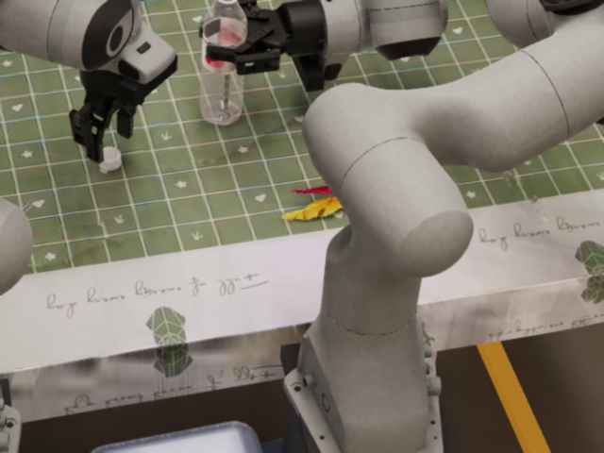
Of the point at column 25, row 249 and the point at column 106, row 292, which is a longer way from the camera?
the point at column 106, row 292
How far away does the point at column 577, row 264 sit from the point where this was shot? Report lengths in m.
~2.21 meters
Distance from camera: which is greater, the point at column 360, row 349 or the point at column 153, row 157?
the point at column 153, row 157
